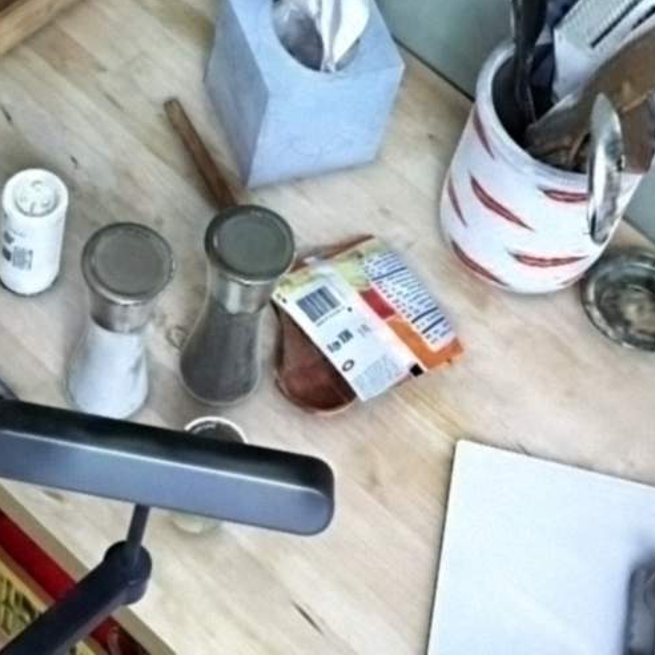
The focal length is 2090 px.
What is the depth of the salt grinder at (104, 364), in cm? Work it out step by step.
True size ~ 5.8 cm
Endpoints: (70, 358), (147, 373)
Apparent size = sqrt((147 - 70)**2 + (373 - 358)**2) = 78 px
Distance from the camera = focal length * true size / apparent size = 2090 * 5.8 / 78 = 155.4 cm
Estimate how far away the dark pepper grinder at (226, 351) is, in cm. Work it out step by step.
True size ~ 5.7 cm
Endpoints: (186, 341), (260, 360)
Apparent size = sqrt((260 - 186)**2 + (360 - 341)**2) = 76 px
Distance from the camera = focal length * true size / apparent size = 2090 * 5.7 / 76 = 156.8 cm
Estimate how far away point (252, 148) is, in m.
1.65
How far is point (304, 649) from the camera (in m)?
1.48
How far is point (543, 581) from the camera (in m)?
1.51
